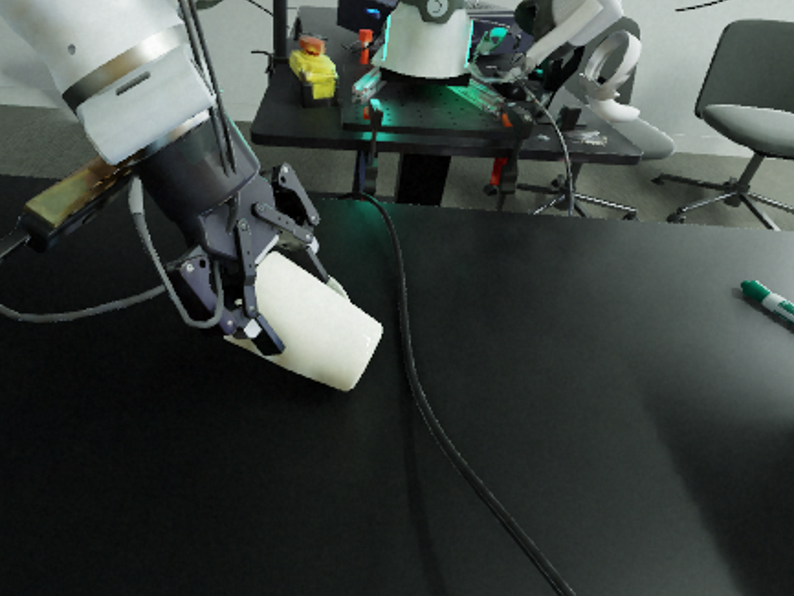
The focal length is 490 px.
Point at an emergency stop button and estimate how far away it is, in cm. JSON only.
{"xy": [312, 70], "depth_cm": 84.2}
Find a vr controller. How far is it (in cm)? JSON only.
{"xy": [604, 94], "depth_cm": 78.8}
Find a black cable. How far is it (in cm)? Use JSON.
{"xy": [459, 463], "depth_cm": 32.6}
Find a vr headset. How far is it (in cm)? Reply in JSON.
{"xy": [556, 8], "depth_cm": 72.3}
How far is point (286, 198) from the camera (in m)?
0.42
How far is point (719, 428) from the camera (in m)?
0.41
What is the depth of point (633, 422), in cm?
40.5
